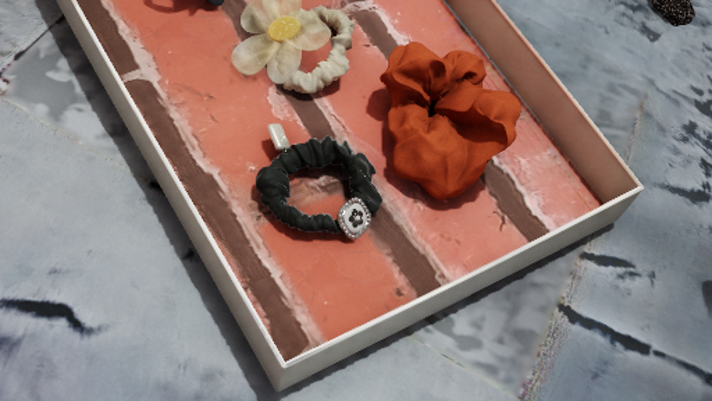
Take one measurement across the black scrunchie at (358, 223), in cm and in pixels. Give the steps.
Physical size ≈ 7.3 cm
Opposite edges: (258, 170), (382, 198)
Size in the image = sqrt((382 - 258)^2 + (198 - 170)^2) = 127 px
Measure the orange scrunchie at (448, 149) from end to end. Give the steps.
Physical size ≈ 8.1 cm
Opposite edges: (387, 67), (486, 162)
Size in the image = sqrt((486 - 387)^2 + (162 - 67)^2) = 137 px
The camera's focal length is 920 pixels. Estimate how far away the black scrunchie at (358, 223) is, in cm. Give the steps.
Depth = focal length * physical size / size in the image = 920 * 7.3 / 127 = 52.9 cm
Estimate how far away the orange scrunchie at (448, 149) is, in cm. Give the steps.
Depth = focal length * physical size / size in the image = 920 * 8.1 / 137 = 54.4 cm
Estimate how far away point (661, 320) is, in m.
0.526
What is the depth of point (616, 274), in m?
0.538
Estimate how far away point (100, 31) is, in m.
0.558
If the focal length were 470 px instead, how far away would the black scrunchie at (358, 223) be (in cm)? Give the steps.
Depth = focal length * physical size / size in the image = 470 * 7.3 / 127 = 27.0 cm
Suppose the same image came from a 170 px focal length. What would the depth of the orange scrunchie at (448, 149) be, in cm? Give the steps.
Depth = focal length * physical size / size in the image = 170 * 8.1 / 137 = 10.1 cm
